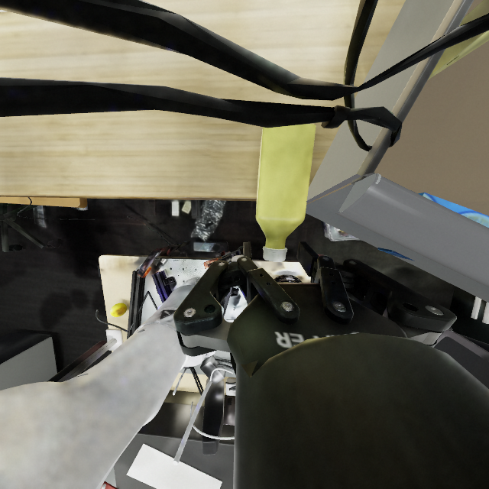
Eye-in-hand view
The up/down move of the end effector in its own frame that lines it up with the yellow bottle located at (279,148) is 10.0 centimeters up.
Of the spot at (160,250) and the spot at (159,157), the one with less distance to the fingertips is the spot at (159,157).
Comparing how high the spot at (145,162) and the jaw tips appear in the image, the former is higher.
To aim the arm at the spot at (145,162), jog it 16.2 centimeters left and 9.3 centimeters up.
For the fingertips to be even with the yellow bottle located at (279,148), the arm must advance 0.8 centimeters.
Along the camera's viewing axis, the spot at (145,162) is 19.2 centimeters out.
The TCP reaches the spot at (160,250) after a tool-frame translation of 28.5 centimeters left, 12.4 centimeters down and 24.6 centimeters forward.
